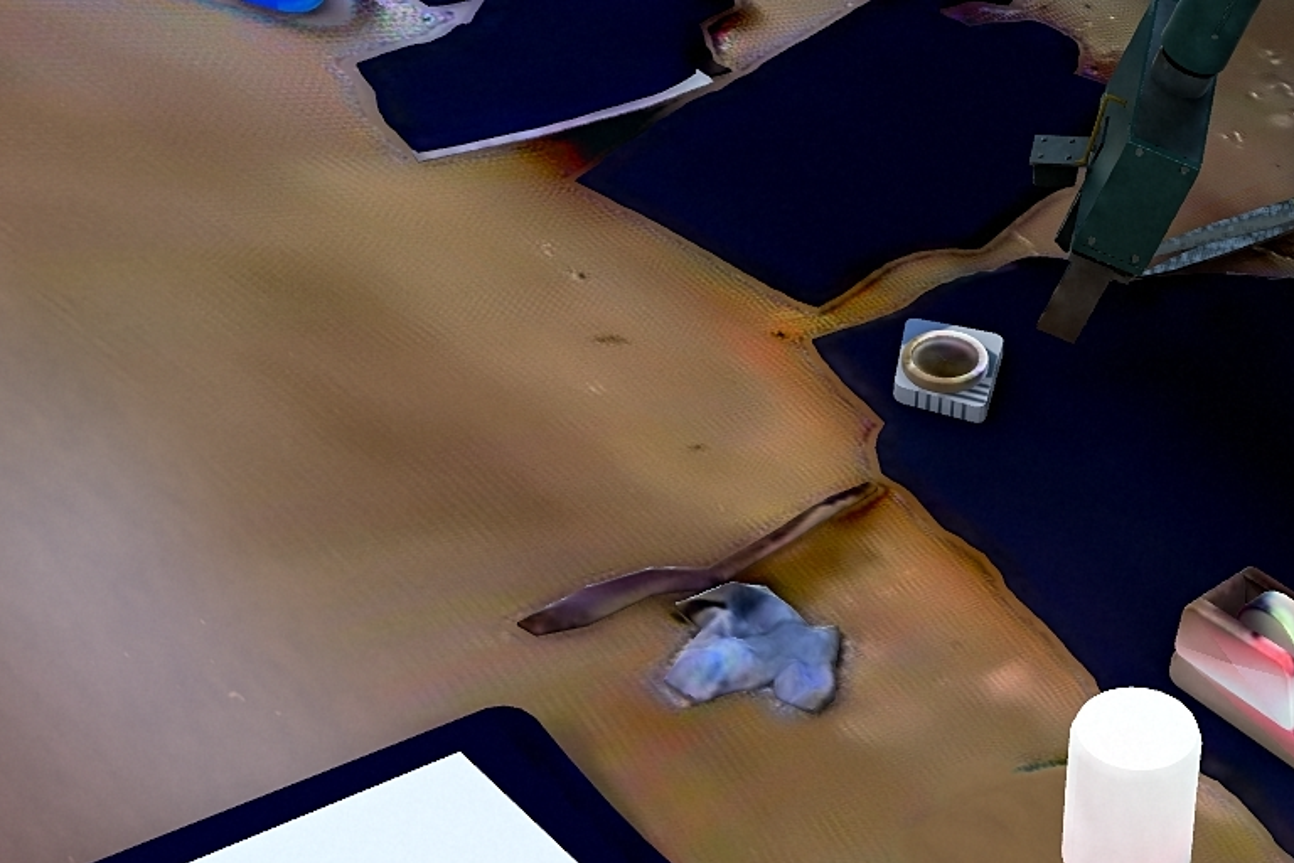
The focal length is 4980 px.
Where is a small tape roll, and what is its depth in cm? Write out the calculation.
Pixel: (939, 371)
Edge pixels: (901, 361), (988, 361)
Apparent size = 988 - 901 = 87 px
Physical size ≈ 5.3 cm
Distance = focal length * physical size / apparent size = 4980 * 5.3 / 87 = 303.4 cm
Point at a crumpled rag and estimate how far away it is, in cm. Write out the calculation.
Pixel: (792, 654)
Edge pixels: (692, 639), (837, 654)
Apparent size = sqrt((837 - 692)^2 + (654 - 639)^2) = 146 px
Physical size ≈ 8.4 cm
Distance = focal length * physical size / apparent size = 4980 * 8.4 / 146 = 286.5 cm
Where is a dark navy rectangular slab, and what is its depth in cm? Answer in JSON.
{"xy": [479, 737], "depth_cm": 276.7}
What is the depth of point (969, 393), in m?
3.026
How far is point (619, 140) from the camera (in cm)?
324.3
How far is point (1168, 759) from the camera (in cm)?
250.5
